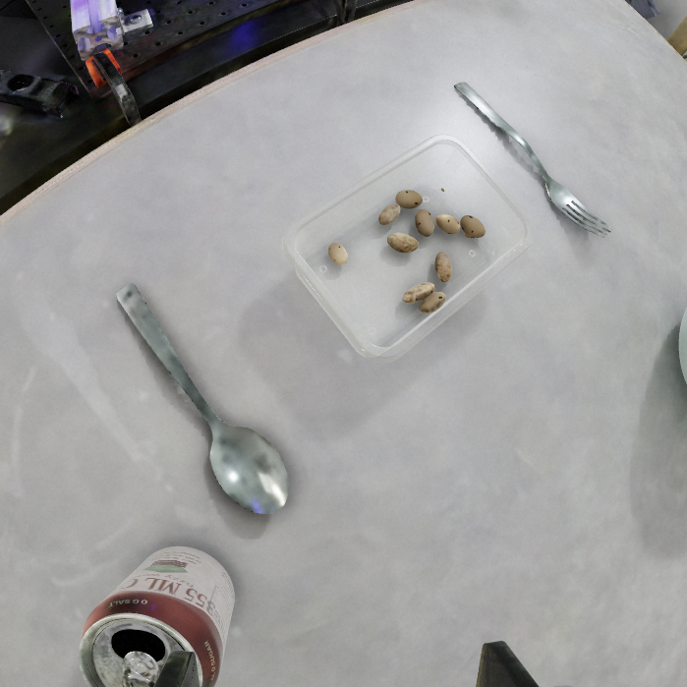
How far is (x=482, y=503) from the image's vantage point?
1.007ft

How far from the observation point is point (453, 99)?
1.244ft

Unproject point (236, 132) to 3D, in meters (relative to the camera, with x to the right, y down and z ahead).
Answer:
(-0.083, -0.168, 0.341)

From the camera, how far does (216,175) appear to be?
33.0 centimetres

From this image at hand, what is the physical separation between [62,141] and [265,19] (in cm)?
24.0

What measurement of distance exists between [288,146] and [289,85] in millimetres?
69

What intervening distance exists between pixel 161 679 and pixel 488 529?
25.9cm

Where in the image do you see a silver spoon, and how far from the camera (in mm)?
(242, 452), 289 mm

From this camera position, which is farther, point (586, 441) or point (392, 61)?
point (392, 61)

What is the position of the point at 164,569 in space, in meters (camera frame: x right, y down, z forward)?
(-0.090, 0.118, 0.211)

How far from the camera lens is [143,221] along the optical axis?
0.315 m

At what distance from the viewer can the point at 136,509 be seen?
0.897 ft

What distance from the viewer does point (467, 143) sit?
1.211ft

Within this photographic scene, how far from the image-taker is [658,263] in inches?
14.84

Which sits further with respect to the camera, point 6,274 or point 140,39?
point 140,39

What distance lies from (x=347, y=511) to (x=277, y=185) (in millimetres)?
237

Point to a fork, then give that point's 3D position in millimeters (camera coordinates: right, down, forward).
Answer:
[561,198], at (193, -125, 369)

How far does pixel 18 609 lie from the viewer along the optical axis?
0.241 meters

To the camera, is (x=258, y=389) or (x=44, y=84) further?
(x=44, y=84)
